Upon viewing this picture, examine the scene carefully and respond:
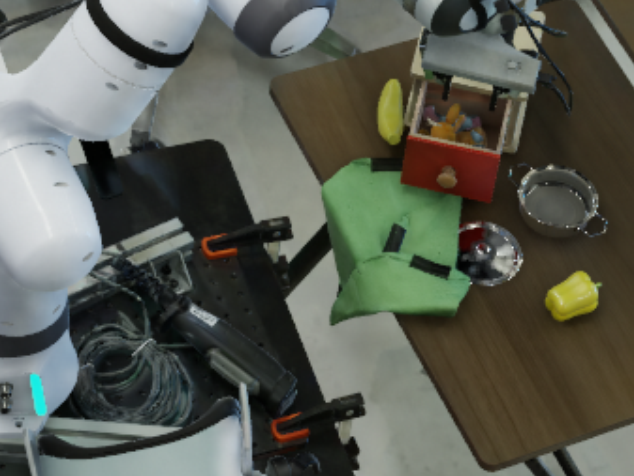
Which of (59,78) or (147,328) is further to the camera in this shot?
(147,328)

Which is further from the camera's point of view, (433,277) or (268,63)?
(268,63)

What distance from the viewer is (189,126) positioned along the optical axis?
161.63 inches

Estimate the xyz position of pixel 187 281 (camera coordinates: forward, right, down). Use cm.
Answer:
(299.0, -15.1, 5.0)

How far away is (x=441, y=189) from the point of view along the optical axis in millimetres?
3153

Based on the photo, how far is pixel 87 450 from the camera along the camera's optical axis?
8.860ft

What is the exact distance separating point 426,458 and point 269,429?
908mm

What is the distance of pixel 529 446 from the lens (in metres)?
2.950

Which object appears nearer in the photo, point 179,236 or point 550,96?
point 179,236

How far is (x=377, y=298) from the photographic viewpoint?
3.056m

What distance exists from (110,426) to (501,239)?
0.584m

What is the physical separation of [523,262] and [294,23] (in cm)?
76.8

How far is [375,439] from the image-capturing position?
12.390 ft

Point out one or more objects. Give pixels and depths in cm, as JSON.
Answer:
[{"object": "black cylinder", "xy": [204, 337], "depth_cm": 290.2}, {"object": "silver pot lid", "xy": [497, 254], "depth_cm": 311.4}, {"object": "green cloth", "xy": [409, 243], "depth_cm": 310.8}, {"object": "yellow bell pepper", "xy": [569, 303], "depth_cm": 303.9}]

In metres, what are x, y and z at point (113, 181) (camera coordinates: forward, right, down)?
(3.097, -0.245, -0.068)

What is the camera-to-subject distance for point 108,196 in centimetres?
308.2

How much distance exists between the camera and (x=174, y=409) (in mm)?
2877

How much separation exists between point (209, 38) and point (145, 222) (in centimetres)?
119.9
